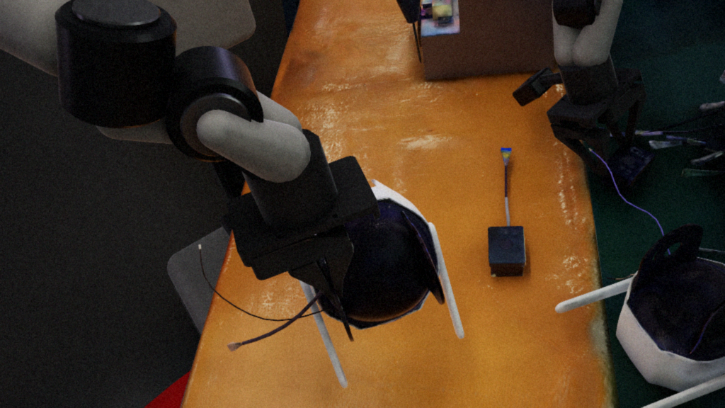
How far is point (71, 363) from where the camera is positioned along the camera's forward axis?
1.69 m

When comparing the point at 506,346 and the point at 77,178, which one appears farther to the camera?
the point at 77,178

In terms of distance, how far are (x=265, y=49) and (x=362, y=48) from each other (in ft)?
4.42

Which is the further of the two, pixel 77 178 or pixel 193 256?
pixel 77 178

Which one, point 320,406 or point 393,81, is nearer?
point 320,406

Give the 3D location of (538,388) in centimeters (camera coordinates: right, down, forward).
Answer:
(18.0, 18.9, 70.3)

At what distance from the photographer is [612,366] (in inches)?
27.78

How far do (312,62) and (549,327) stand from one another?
59.3 cm

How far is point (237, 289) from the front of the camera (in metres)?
0.85

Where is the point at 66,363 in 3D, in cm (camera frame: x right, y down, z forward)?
(-72.6, 39.0, 168.7)

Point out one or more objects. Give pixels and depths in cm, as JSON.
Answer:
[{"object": "black box module", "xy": [511, 260], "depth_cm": 77.3}]

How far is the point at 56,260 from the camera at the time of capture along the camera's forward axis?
1913 mm

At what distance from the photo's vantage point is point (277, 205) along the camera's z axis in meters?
0.46

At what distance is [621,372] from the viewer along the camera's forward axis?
70.4cm

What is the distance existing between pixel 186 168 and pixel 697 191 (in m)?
1.55

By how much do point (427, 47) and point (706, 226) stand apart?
1.443ft

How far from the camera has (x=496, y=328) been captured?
755mm

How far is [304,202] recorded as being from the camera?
0.46 meters
